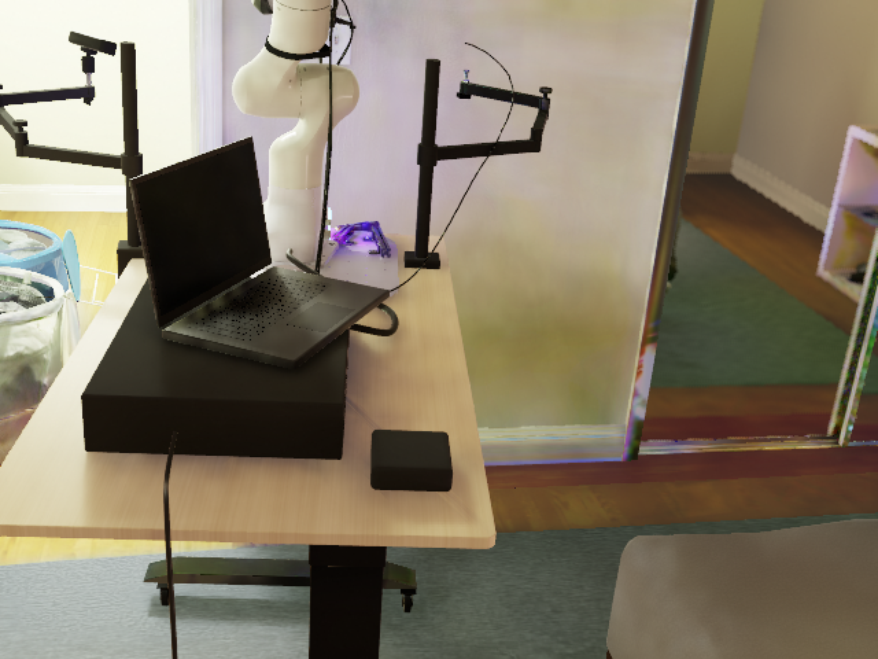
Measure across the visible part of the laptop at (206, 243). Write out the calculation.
Physical span ≈ 22.6 cm
Endpoints: (190, 158), (217, 294)
Apparent span = √((217 - 190)² + (294 - 158)²) = 139 px
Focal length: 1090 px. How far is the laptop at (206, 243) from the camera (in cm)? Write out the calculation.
Depth = focal length × physical span / apparent span = 1090 × 22.6 / 139 = 177.2 cm
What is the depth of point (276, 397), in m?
1.50
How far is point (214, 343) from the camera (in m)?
1.61
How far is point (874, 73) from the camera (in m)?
3.26
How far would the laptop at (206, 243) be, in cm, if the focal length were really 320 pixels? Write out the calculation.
Depth = focal length × physical span / apparent span = 320 × 22.6 / 139 = 52.0 cm
